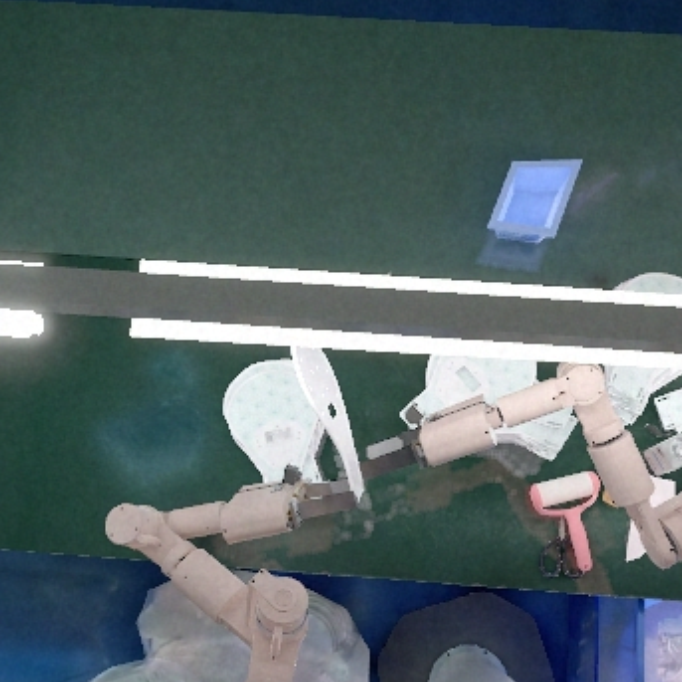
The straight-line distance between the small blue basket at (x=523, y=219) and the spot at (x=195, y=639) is 1.28m.
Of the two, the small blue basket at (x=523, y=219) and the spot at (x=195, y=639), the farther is the spot at (x=195, y=639).
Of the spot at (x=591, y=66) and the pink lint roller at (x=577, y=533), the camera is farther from the spot at (x=591, y=66).
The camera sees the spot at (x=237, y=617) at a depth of 1.19m.
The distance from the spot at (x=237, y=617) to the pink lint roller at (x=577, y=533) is 0.68m.
